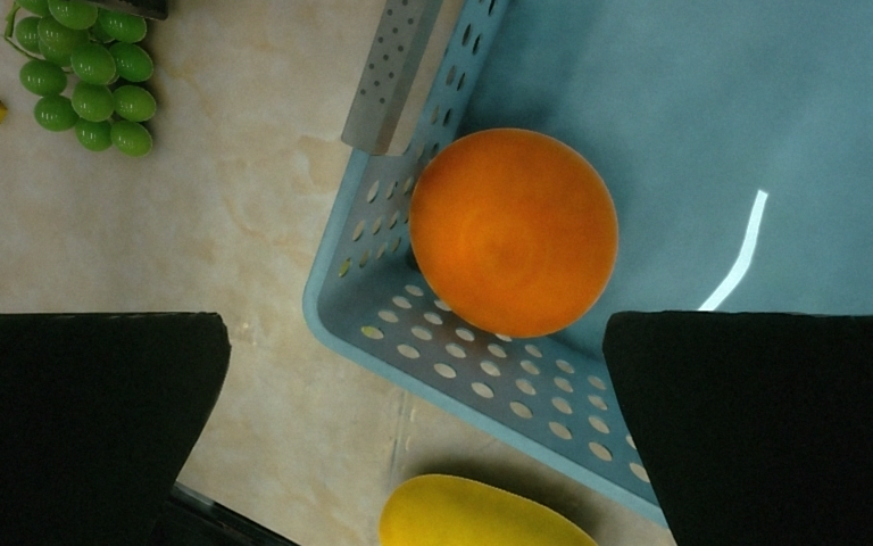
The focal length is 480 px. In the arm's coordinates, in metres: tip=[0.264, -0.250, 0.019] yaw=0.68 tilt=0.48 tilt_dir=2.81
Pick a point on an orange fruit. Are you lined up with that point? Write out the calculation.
Orange fruit: at (495, 241)
Spot straight below the gripper: (477, 248)
Offset right in the picture ≈ 0.006 m
Offset up in the picture ≈ 0.003 m
Picture right, in the arm's axes = (cos(yaw), sin(yaw)) = (cos(0.68), sin(0.68)) = (0.778, 0.629)
Picture up, in the arm's axes = (-sin(yaw), cos(yaw)) = (-0.629, 0.778)
Move = offset right × picture right + offset up × picture up = 0.006 × (0.778, 0.629) + 0.003 × (-0.629, 0.778) = (0.003, 0.006) m
Goal = tip + move = (0.264, -0.250) + (0.003, 0.006) = (0.267, -0.244) m
Length of the move = √(0.003² + 0.006²) = 0.007 m
Lined up (within 0.02 m)? 0.007 < 0.02, so yes
